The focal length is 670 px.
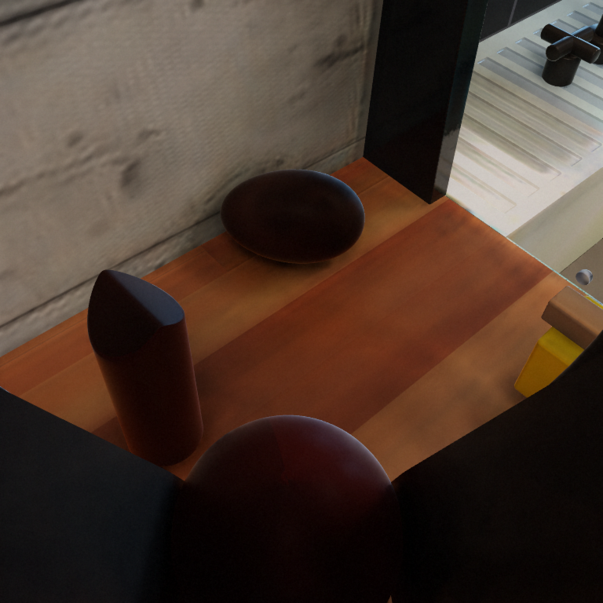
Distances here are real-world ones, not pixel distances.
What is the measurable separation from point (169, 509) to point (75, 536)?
0.032 meters

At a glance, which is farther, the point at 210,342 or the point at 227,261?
the point at 227,261

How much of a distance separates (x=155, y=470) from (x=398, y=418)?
0.574 feet

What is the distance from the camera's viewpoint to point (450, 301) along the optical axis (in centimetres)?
27.9

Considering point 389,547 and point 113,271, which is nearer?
point 389,547

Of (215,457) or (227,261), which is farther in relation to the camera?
(227,261)

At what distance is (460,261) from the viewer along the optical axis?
11.57 inches

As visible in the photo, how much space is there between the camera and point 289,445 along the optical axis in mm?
82

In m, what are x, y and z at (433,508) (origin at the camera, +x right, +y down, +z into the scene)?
(0.014, 0.022, 0.070)

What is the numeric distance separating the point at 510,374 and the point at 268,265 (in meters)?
0.109

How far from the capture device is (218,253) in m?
0.292

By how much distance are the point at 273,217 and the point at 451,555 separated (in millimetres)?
207

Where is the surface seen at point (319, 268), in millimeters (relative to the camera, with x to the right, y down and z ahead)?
(8, -14, 288)

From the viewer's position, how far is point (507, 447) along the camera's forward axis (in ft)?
0.158

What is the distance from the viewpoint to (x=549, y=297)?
0.283 meters

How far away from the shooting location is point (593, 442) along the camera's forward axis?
3.5 cm

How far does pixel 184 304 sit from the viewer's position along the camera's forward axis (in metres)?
0.273
